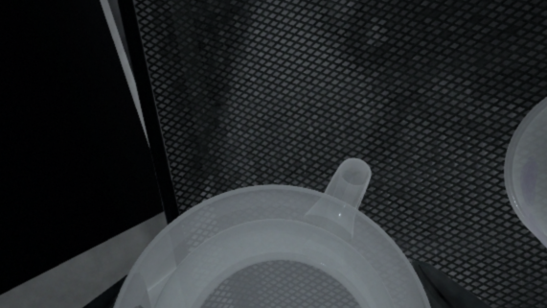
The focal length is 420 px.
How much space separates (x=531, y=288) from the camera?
180 mm

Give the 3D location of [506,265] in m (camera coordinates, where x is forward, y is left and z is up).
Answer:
(0.177, -0.099, -0.047)

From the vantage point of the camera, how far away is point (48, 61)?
0.177m

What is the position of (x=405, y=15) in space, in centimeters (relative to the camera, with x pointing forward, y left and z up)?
(17.5, -5.5, 5.7)

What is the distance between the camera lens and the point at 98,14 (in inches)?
8.41

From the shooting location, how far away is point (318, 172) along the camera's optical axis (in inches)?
8.02

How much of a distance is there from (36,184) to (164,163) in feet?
0.172

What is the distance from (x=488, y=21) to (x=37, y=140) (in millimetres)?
184

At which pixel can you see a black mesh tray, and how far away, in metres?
[222,110], 0.209 metres

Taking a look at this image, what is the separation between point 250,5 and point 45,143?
0.348 feet

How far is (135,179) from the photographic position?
206 millimetres

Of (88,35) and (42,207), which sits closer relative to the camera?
(42,207)

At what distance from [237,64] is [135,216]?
0.086 metres

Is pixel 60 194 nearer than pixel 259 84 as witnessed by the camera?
Yes

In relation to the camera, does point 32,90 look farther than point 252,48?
No

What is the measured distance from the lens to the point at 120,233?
0.616ft

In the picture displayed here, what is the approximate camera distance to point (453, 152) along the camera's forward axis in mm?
177

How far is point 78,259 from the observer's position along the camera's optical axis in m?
0.165
